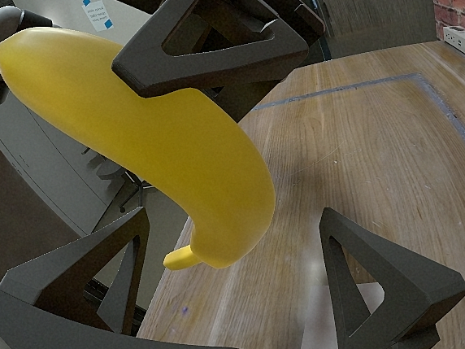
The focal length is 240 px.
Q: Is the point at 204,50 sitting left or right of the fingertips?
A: Left
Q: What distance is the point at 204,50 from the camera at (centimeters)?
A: Approx. 14.5 centimeters
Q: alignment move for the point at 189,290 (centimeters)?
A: Left 5.6 centimeters, then down 20.1 centimeters
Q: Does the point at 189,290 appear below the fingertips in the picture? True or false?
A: True
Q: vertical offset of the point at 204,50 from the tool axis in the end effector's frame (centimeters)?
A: Up 7.4 centimeters
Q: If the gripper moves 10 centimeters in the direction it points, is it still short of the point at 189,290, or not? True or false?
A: False
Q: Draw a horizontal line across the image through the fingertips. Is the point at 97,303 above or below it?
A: Below
